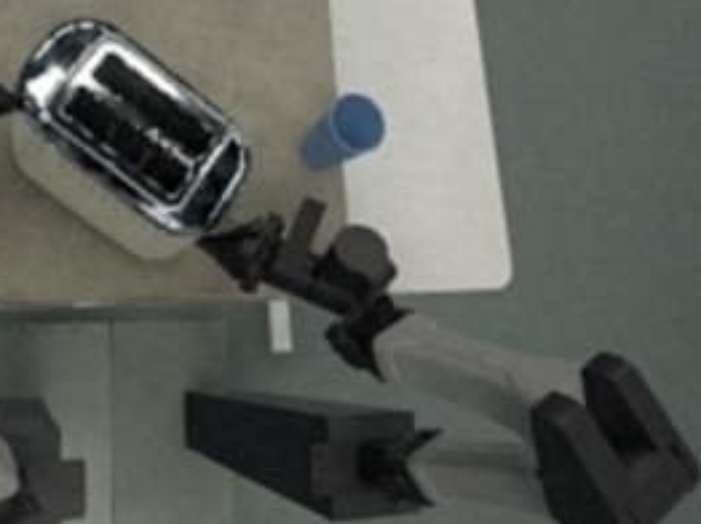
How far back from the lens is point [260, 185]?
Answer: 3 ft
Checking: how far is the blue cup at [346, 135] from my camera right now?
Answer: 3 ft
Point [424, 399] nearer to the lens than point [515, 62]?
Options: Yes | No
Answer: Yes
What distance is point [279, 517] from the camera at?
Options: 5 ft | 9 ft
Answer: 5 ft
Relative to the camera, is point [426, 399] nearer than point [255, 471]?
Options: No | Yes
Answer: No
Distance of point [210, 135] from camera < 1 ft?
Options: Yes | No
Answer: No
